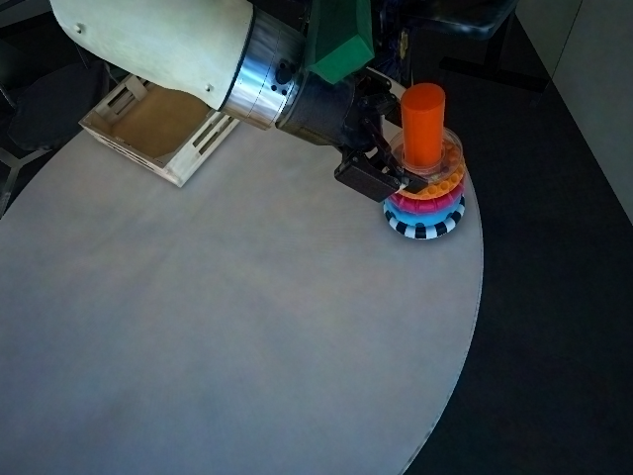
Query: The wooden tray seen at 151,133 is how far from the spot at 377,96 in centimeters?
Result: 55.0 cm.
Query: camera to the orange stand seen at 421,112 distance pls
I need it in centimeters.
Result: 31.4 cm.
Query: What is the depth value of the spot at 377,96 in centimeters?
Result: 35.9 cm.
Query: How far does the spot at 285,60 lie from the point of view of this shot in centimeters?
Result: 27.0 cm.
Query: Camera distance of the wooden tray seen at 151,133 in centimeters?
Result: 72.0 cm.
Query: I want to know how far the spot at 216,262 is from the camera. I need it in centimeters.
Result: 53.1 cm.
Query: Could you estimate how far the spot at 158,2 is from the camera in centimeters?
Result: 23.0 cm.
